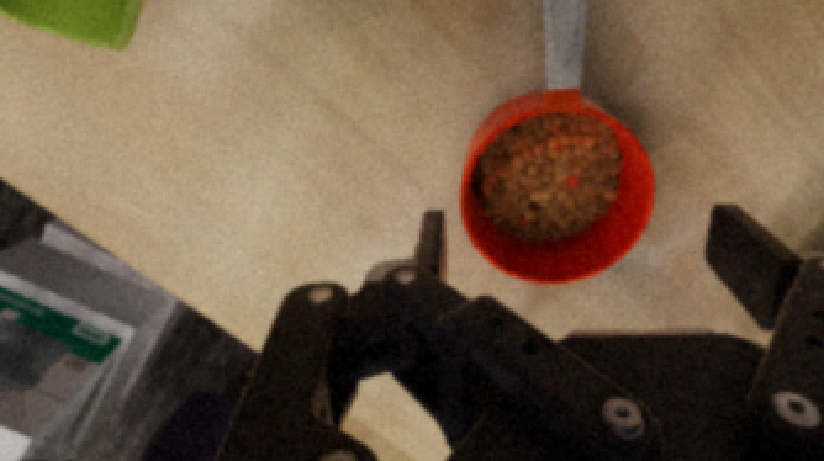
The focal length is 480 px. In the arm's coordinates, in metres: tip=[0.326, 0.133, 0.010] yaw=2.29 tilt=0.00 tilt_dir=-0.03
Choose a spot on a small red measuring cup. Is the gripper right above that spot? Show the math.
Small red measuring cup: pixel (546, 203)
Going straight down, the gripper lands at: (552, 176)
Offset right in the picture: about -0.002 m
Offset up in the picture: about -0.011 m
Picture right, in the arm's axes = (cos(yaw), sin(yaw)) = (cos(2.29), sin(2.29)) = (-0.659, 0.752)
Picture up, in the arm's axes = (-sin(yaw), cos(yaw)) = (-0.752, -0.659)
Move = offset right * picture right + offset up * picture up = -0.002 * (-0.659, 0.752) + (-0.011) * (-0.752, -0.659) = (0.010, 0.006) m
Target = tip + move = (0.326, 0.133) + (0.010, 0.006) = (0.336, 0.139) m
Length of the move = sqrt(0.010^2 + 0.006^2) = 0.012 m
Lined up (within 0.02 m)? 0.012 < 0.02, so yes
